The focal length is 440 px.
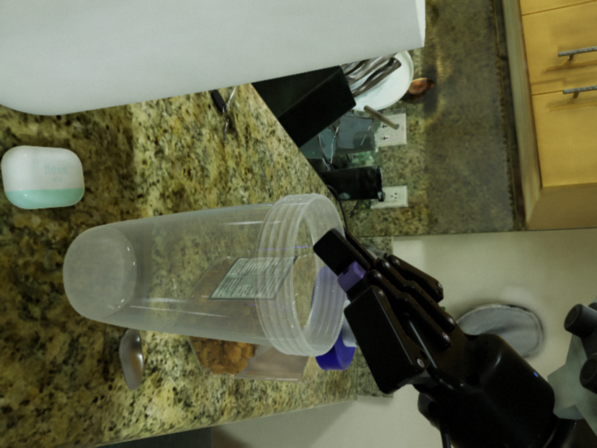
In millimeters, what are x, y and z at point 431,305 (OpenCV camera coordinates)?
(91, 56, 301)

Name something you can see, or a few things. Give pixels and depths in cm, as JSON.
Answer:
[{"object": "clear tall cup", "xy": [118, 272], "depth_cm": 28.2}, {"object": "spoon", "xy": [135, 366], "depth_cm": 40.5}]

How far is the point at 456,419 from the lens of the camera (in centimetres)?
26.8

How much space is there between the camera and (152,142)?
461 millimetres

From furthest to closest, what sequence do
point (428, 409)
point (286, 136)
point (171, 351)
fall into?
point (286, 136) → point (171, 351) → point (428, 409)

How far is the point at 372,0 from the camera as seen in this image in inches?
9.45

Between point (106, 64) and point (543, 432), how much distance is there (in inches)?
13.82

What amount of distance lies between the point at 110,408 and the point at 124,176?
8.31 inches

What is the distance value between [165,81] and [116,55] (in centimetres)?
3.8

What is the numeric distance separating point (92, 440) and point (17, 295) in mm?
146

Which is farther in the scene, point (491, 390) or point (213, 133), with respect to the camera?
point (213, 133)

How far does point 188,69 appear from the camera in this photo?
11.42 inches

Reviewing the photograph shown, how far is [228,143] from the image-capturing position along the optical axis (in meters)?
0.614

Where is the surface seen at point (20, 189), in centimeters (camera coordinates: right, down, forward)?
(-18.9, -2.4, 29.9)

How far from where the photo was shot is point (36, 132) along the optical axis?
0.334 meters

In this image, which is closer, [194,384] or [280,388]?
[194,384]

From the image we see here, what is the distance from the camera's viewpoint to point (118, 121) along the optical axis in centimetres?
41.6

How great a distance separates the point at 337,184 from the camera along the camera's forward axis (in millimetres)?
1164
